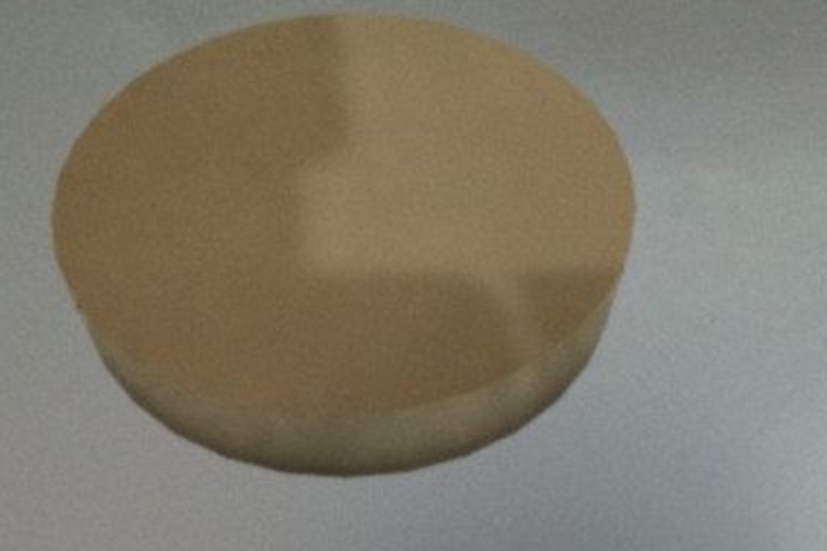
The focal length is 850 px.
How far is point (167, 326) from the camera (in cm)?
12.8
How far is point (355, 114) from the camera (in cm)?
15.9
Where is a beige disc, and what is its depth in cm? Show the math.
Pixel: (434, 213)
Opposite edges: (61, 271), (634, 219)
Size in the image = √((634 − 61)² + (271 − 219)²) = 575 px
True size ≈ 9.3 cm
Depth = focal length × true size / size in the image = 850 × 9.3 / 575 = 13.7 cm
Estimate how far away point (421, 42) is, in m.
0.173
